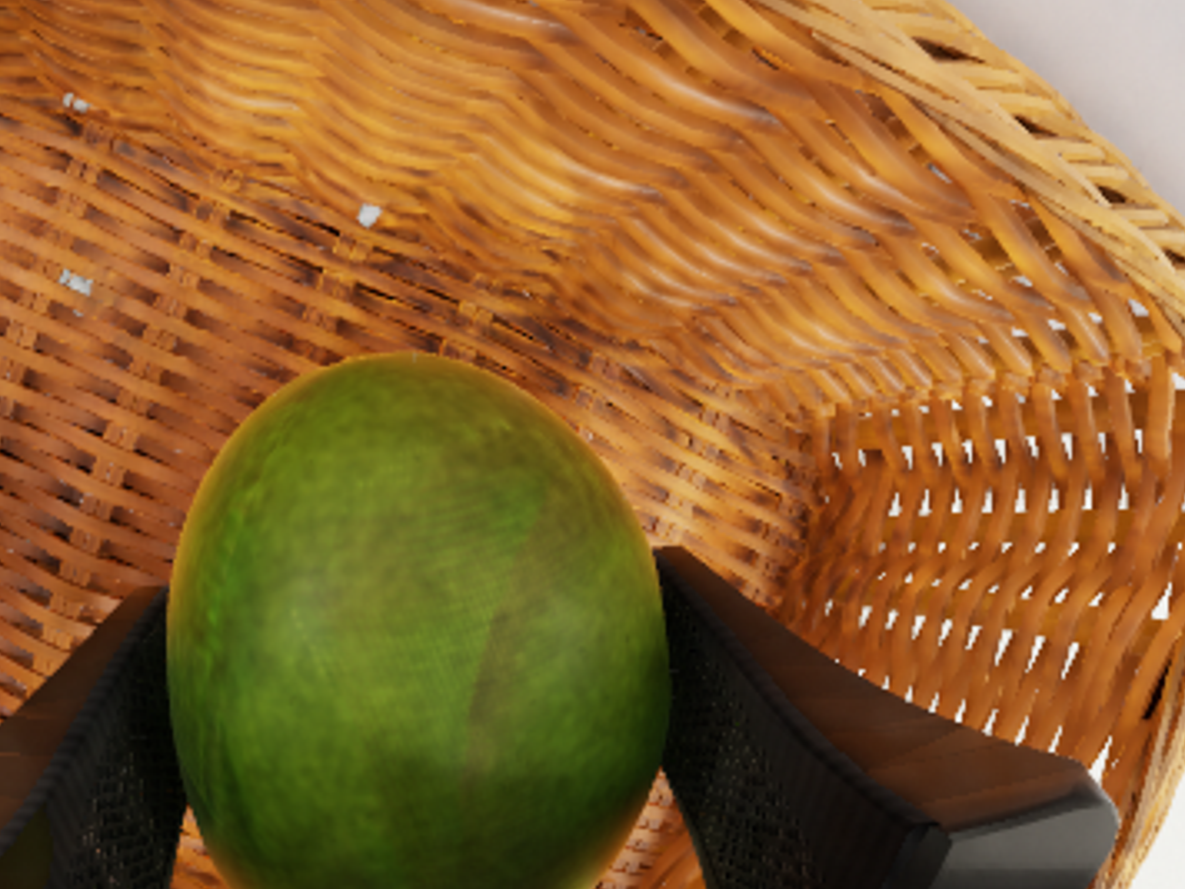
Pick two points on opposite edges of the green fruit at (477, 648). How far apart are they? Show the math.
Physical size ~ 5.7 cm
Edge pixels: (166, 677), (665, 632)
Size in pixels = sqrt((665 - 166)**2 + (677 - 632)**2) = 501 px
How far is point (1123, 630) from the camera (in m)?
0.105
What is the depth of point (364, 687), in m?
0.081
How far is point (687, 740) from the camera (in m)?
0.107
